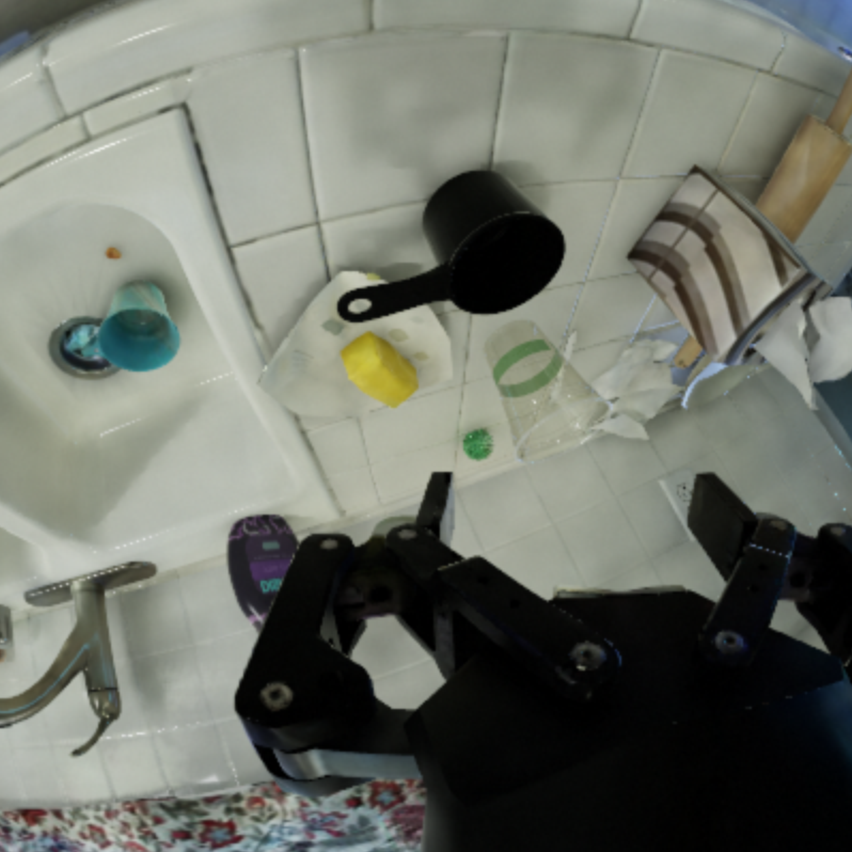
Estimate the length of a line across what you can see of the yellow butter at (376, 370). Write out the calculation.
Actual size ≈ 4.4 cm
Endpoints: (358, 389), (397, 351)
Apparent size = sqrt((397 - 358)^2 + (389 - 351)^2) = 54 px
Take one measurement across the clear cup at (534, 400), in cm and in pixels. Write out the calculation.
Actual size ≈ 12.5 cm
Endpoints: (485, 348), (577, 446)
Apparent size = sqrt((577 - 485)^2 + (446 - 348)^2) = 134 px
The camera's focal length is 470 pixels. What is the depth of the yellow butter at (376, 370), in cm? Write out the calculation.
Depth = focal length * actual size / apparent size = 470 * 4.4 / 54 = 38.3 cm
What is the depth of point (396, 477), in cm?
59.2
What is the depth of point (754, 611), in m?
0.074
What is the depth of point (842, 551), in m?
0.095
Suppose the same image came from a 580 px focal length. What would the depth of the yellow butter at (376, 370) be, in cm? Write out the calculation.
Depth = focal length * actual size / apparent size = 580 * 4.4 / 54 = 47.3 cm
